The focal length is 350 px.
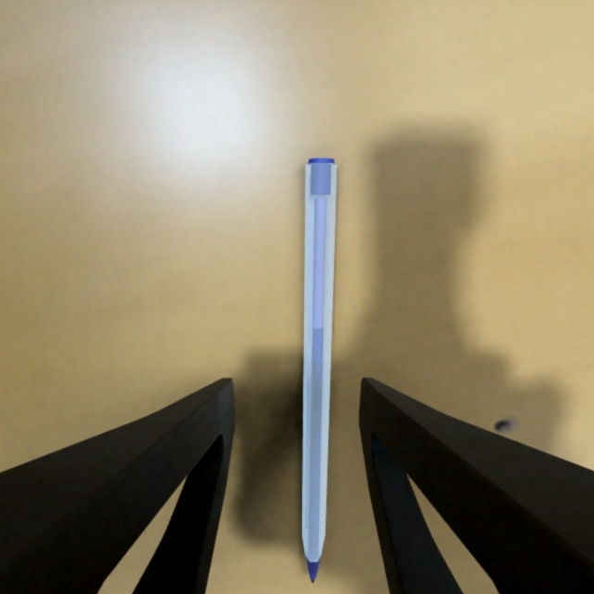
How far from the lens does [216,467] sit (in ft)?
0.247

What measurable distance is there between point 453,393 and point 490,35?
98 mm

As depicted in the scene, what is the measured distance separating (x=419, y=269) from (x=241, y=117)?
6.4 cm

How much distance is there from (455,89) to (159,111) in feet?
0.249

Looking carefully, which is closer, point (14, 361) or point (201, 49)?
point (201, 49)

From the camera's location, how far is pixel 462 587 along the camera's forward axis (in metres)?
0.132

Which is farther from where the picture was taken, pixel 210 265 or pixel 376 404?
pixel 210 265

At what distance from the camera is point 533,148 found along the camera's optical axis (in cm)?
9.1

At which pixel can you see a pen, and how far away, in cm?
[324,214], 8.9 cm

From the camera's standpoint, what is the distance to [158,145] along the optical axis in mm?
92

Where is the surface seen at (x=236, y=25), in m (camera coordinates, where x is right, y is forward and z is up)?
(-0.015, 0.085, 0.066)

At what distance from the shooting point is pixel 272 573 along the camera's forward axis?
5.18 inches

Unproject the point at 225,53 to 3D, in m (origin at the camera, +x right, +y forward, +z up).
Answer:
(-0.018, 0.086, 0.061)

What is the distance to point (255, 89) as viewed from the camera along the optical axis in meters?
0.089

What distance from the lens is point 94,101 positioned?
0.090m

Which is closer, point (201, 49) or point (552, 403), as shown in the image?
point (201, 49)

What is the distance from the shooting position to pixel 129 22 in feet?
0.279
